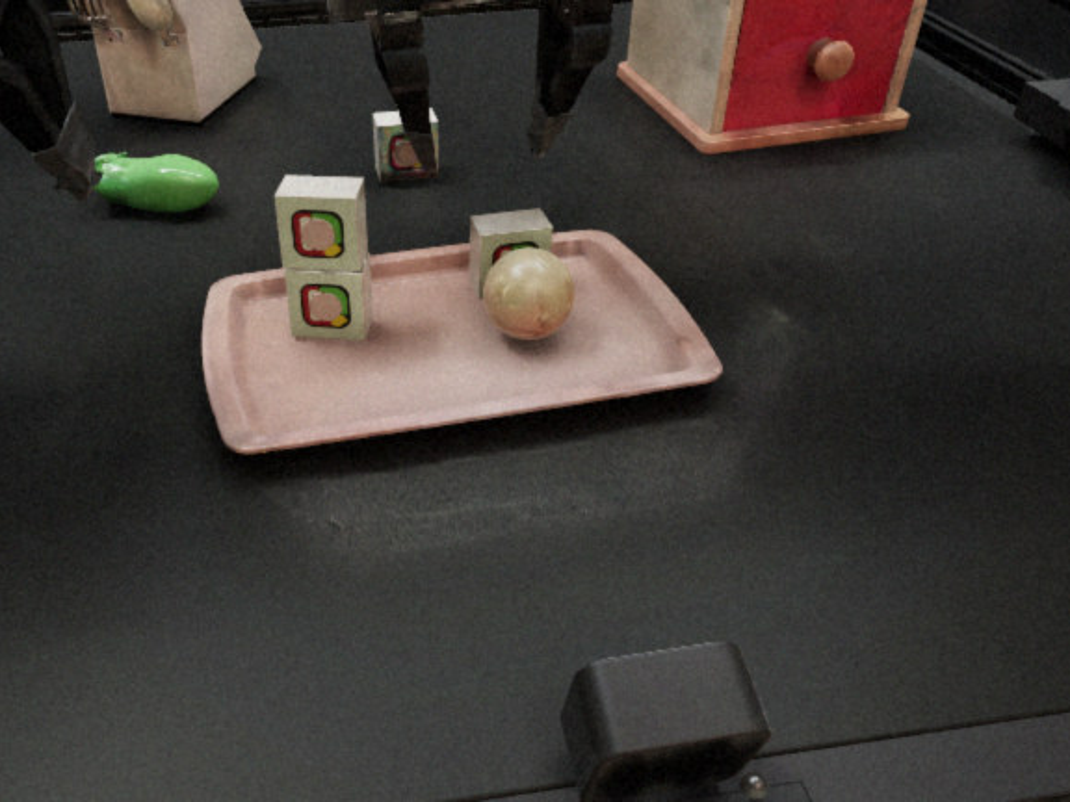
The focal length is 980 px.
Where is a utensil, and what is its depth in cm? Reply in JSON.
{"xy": [143, 10], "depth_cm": 60.5}
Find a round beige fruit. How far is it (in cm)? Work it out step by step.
Position in the image: (528, 284)
Edges: (496, 326), (560, 261)
Size in pixels = sqrt((560 - 496)^2 + (326 - 261)^2) = 91 px
True size ≈ 4.1 cm
Depth = focal length * true size / size in pixels = 980 * 4.1 / 91 = 44.2 cm
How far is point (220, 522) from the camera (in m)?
0.378
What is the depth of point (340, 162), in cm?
63.0
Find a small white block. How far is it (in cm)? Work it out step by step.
Position in the image: (337, 210)
Edges: (321, 176), (321, 269)
Size in pixels = 269 - 176 = 93 px
True size ≈ 4.1 cm
Depth = focal length * true size / size in pixels = 980 * 4.1 / 93 = 43.2 cm
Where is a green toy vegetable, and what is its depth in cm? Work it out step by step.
Position in the image: (194, 184)
Edges: (155, 211), (157, 156)
Size in pixels = sqrt((157 - 155)^2 + (211 - 156)^2) = 55 px
True size ≈ 3.2 cm
Depth = focal length * true size / size in pixels = 980 * 3.2 / 55 = 57.0 cm
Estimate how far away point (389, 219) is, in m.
0.568
